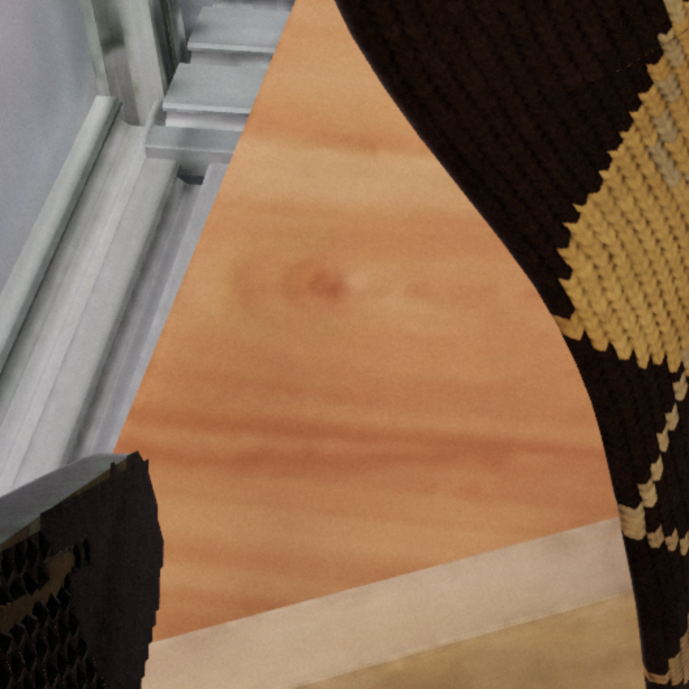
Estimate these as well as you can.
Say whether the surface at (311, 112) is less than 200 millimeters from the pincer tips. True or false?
false
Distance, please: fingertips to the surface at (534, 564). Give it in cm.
Looks like 15.8 centimeters.
